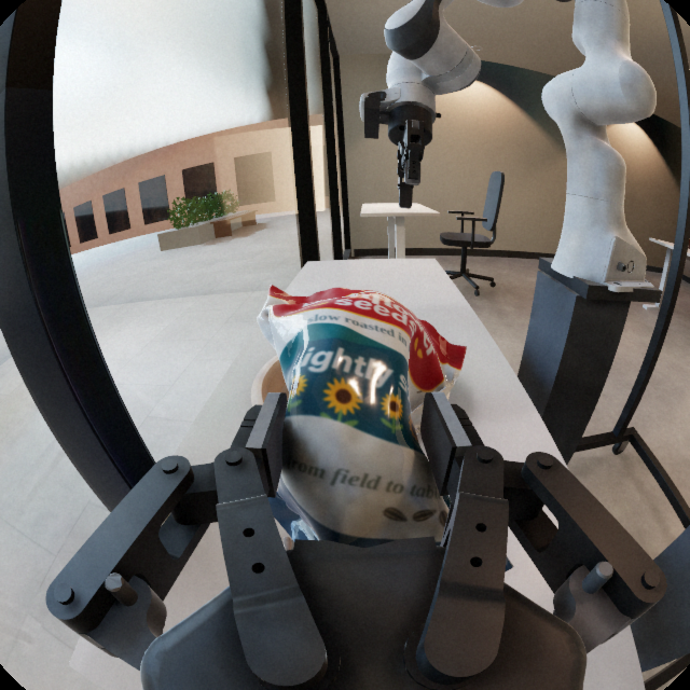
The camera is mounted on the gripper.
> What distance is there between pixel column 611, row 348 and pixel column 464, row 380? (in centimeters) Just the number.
36.5
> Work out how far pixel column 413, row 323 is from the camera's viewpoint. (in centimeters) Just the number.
16.2
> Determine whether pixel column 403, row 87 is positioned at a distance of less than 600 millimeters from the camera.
yes
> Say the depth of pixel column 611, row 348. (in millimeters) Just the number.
462
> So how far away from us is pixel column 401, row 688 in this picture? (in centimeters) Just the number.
3.0
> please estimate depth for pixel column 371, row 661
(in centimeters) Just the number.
3.5
